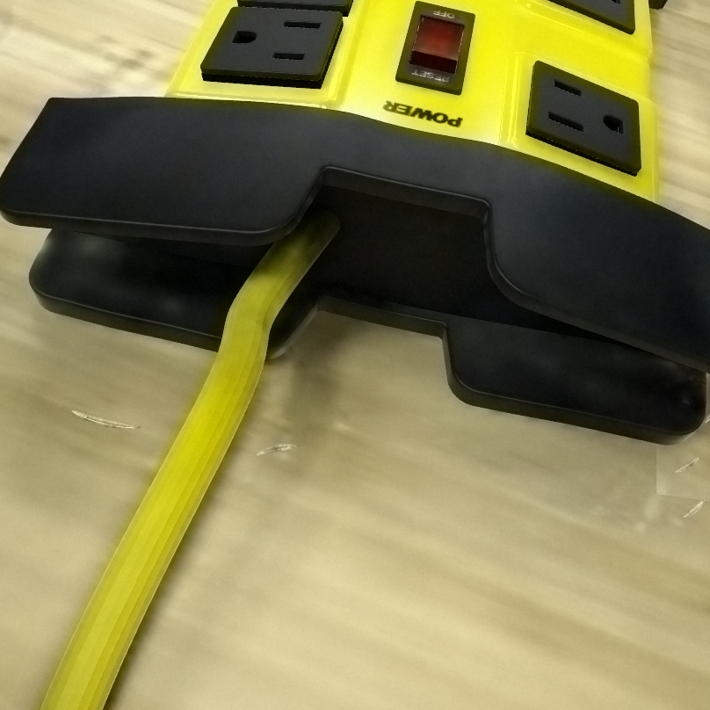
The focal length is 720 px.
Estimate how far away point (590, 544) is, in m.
0.155
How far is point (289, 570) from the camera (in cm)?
14.3
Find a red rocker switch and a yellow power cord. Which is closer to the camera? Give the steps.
Red rocker switch: pixel (432, 49), depth ≈ 16.8 cm
Yellow power cord: pixel (132, 597), depth ≈ 12.0 cm
Depths: 12.0 < 16.8
Answer: yellow power cord
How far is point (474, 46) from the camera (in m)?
0.175
